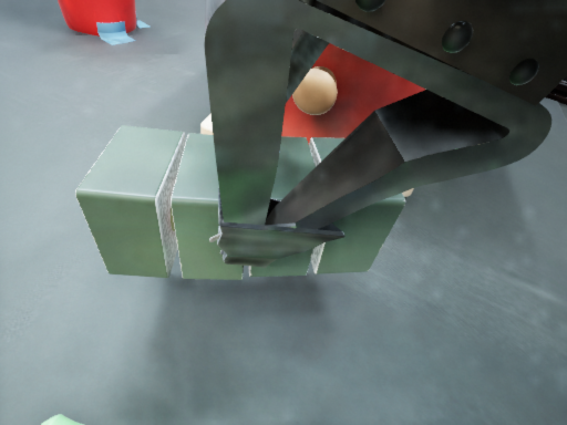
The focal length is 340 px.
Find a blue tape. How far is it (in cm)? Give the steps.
Location: (109, 35)
Opposite edges: (115, 22), (116, 44)
Apparent span = sqrt((116 - 115)^2 + (44 - 22)^2) = 22 px
Real span ≈ 2.1 cm
Distance = focal length * real span / apparent span = 340 * 2.1 / 22 = 32.5 cm
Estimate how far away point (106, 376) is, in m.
0.118
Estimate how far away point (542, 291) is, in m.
0.178
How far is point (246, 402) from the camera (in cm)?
11.9
